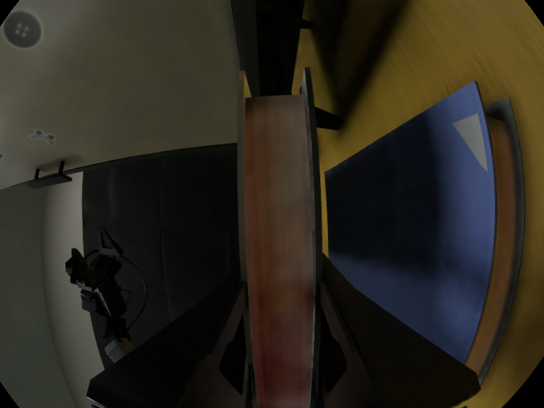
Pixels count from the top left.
The point at column 331, row 192 appears at a camera distance of 10.6 inches.
Of the point at column 193, row 30 and the book at pixel column 295, row 245, the shallower in depth is the book at pixel column 295, row 245.
Of the point at column 449, row 285 and the point at column 23, row 156, the lower depth value goes to the point at column 449, row 285.
